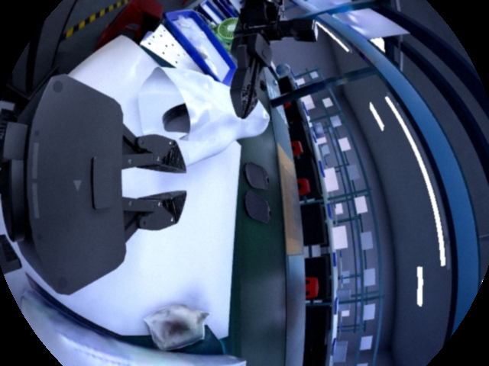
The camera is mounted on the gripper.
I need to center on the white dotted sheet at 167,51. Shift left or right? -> left
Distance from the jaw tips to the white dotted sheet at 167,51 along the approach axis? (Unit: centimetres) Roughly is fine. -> about 14 cm
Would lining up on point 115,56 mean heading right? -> nope
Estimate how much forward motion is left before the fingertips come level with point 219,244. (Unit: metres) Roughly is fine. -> about 0.18 m
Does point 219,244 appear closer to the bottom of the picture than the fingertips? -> yep
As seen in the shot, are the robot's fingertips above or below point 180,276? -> above
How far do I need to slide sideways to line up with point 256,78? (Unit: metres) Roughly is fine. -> 0.08 m right
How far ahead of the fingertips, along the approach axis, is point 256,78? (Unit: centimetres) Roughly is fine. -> about 12 cm
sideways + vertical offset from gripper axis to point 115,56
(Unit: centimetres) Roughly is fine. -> 18 cm left, 25 cm up
